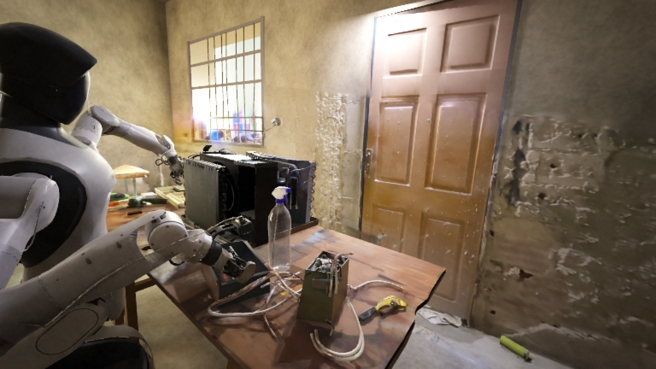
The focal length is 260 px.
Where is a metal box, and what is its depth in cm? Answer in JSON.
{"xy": [314, 298], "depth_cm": 68.2}
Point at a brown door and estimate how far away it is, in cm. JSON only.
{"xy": [425, 155], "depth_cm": 177.6}
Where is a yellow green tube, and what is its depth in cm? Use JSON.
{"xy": [511, 343], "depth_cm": 153.6}
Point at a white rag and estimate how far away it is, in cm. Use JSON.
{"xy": [439, 317], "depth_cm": 180.5}
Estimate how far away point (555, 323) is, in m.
1.47
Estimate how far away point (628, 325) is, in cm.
129.0
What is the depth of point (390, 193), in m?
1.96
